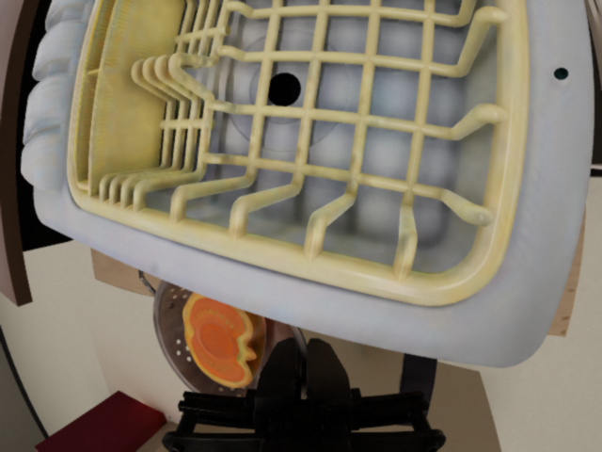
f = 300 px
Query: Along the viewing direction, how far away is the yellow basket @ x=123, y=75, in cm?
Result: Roughly 11.3 cm.
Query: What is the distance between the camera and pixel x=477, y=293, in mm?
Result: Pixel x=477, y=293 sits about 72 mm away.
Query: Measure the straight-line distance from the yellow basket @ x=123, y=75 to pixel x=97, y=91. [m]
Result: About 0.016 m.
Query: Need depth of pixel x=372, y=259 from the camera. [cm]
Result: Pixel x=372, y=259 sits about 10.5 cm away.
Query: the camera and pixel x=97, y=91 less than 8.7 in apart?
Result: Yes.
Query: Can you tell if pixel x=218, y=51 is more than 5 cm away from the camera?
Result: Yes.
